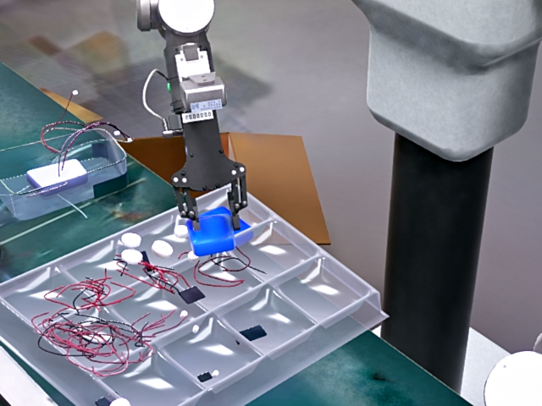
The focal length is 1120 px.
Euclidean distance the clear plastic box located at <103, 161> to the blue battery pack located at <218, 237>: 0.37 metres.
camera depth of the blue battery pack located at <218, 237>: 1.32 metres.
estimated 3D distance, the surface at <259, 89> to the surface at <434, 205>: 1.85 metres.
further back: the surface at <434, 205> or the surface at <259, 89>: The surface at <259, 89>.
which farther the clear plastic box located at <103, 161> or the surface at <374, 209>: The surface at <374, 209>.
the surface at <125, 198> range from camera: 1.55 metres.
